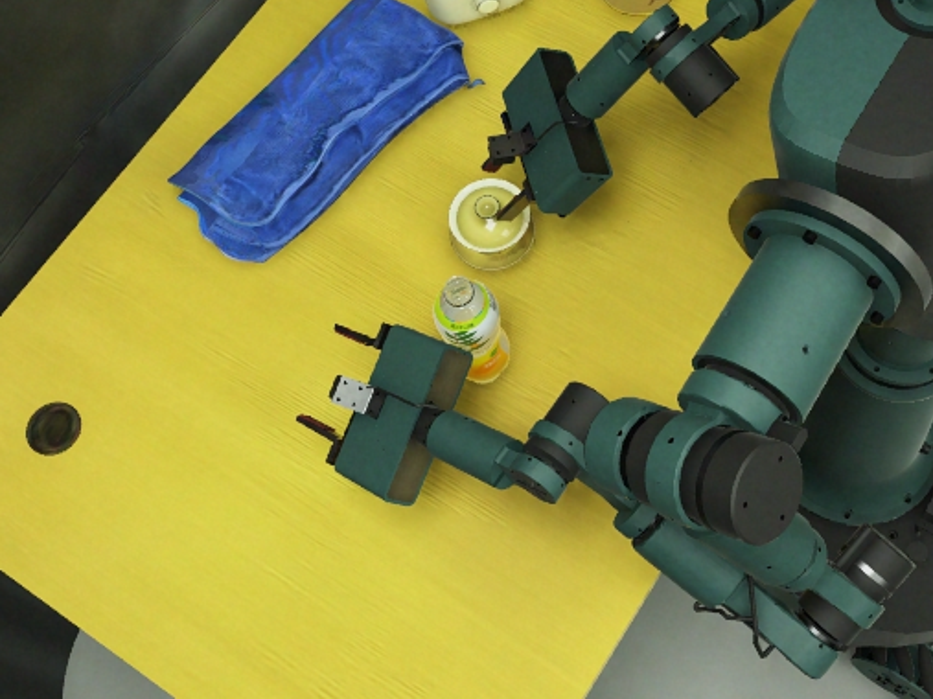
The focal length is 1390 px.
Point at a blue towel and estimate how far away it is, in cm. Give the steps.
Location: (356, 114)
Opposite edges: (198, 219), (439, 24)
Apparent span = sqrt((439 - 198)^2 + (219 - 24)^2) = 310 px
Actual span: about 36.3 cm
Depth = focal length * actual span / apparent span = 1390 * 36.3 / 310 = 162.8 cm
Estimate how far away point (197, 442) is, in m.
1.502
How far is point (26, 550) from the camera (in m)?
1.462
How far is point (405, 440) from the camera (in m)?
1.273
